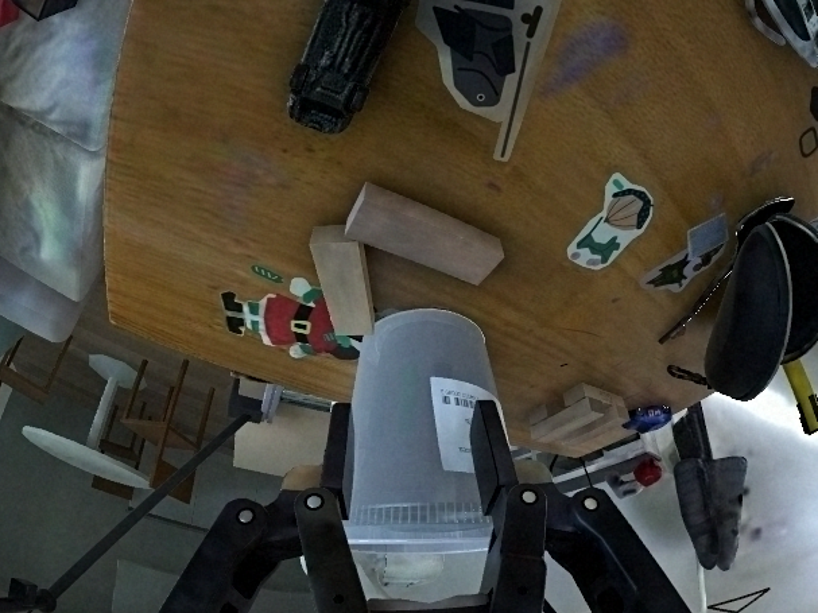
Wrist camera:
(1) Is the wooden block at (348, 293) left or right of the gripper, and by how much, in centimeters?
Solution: 3.1cm left.
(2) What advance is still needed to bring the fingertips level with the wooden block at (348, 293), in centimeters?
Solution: 8.4cm.
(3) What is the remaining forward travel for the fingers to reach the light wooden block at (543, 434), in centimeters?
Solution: 12.7cm.
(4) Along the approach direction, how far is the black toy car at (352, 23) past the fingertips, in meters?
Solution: 0.033m.
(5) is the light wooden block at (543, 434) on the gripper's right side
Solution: Yes.
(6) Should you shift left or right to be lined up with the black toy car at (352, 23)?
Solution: Left.
